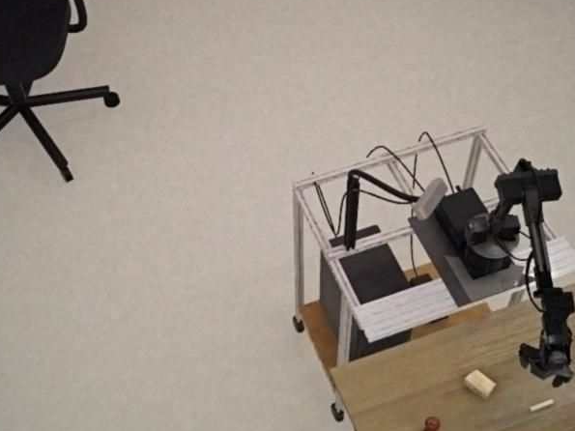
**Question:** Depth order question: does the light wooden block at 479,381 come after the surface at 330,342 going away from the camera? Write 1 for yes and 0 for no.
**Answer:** 0

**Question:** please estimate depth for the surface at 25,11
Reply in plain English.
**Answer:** The depth is 2.73 metres.

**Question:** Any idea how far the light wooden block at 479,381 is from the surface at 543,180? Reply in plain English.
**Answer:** My estimate is 0.42 metres.

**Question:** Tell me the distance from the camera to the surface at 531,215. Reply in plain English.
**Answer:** It's about 1.47 metres away.

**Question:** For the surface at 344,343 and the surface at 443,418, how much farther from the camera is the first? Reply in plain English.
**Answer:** About 0.38 metres further away.

